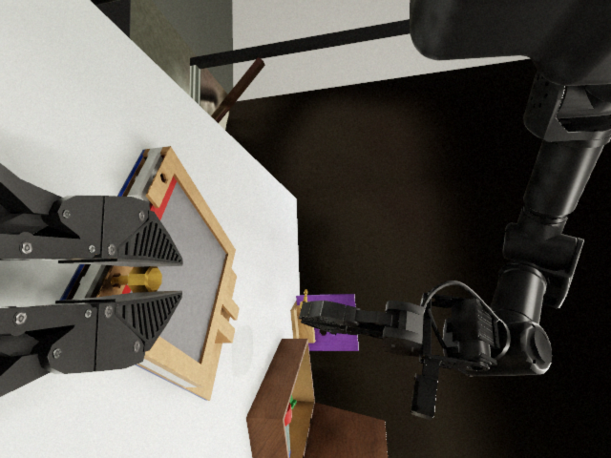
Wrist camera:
<question>Which is farther away in this picture, the wooden-framed board at [168, 364] or the brass-gold peg at [146, 274]?
A: the brass-gold peg
B: the wooden-framed board</question>
<answer>B</answer>
<question>Which is farther away in this picture, point [92, 350] or point [314, 432]?
A: point [314, 432]
B: point [92, 350]</question>
<answer>A</answer>
<question>Which is farther away in this picture, point [552, 255] or point [303, 48]?
A: point [303, 48]
B: point [552, 255]</question>
<answer>A</answer>
<question>Which is farther away in this picture, point [439, 298] or point [579, 241]?
A: point [439, 298]
B: point [579, 241]</question>
<answer>B</answer>
<question>the depth at point [296, 351]?
A: 116.6 cm
B: 28.2 cm
C: 57.3 cm
D: 237.2 cm</question>
<answer>C</answer>
<question>The brass-gold peg at [146, 274] is how far from the wooden-framed board at [168, 364]?
A: 30.6 cm
B: 9.2 cm
C: 16.7 cm
D: 55.9 cm</question>
<answer>B</answer>
<question>I'd like to know the distance between point [552, 255] and point [439, 298].
A: 16.7 cm
B: 28.9 cm</question>
<answer>B</answer>
<question>Find the distance between point [92, 350] and point [579, 241].
A: 7.4 cm
B: 16.1 cm
C: 35.3 cm
D: 77.2 cm</question>
<answer>D</answer>
